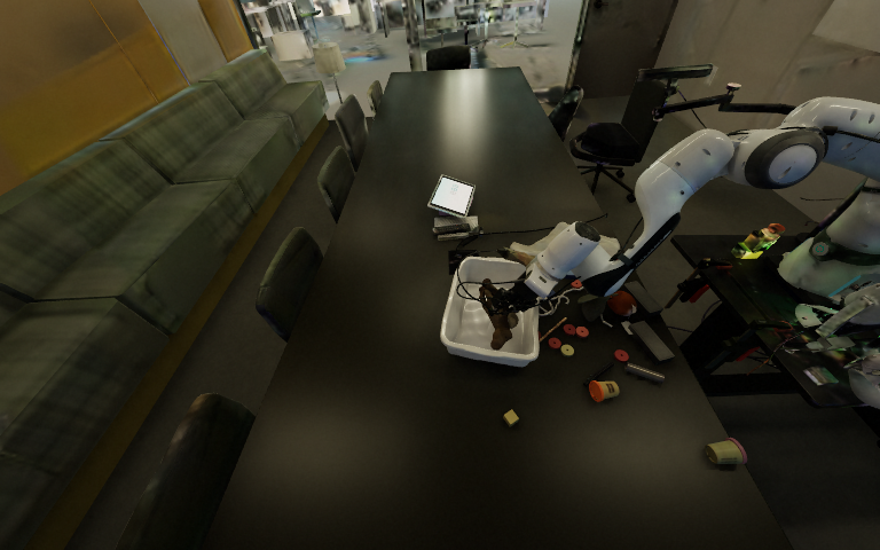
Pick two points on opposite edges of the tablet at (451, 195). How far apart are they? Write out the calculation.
Physical size ≈ 17.5 cm
Edges: (434, 190), (470, 202)
Size in the image = √((470 - 434)² + (202 - 190)²) = 38 px
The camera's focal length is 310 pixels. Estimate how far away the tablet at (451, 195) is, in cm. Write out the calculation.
Depth = focal length · physical size / size in the image = 310 · 17.5 / 38 = 142.8 cm
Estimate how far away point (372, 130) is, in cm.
216.8
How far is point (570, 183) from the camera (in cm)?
152.0
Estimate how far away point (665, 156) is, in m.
0.686
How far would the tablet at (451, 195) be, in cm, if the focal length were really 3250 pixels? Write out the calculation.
Depth = focal length · physical size / size in the image = 3250 · 17.5 / 38 = 1496.7 cm
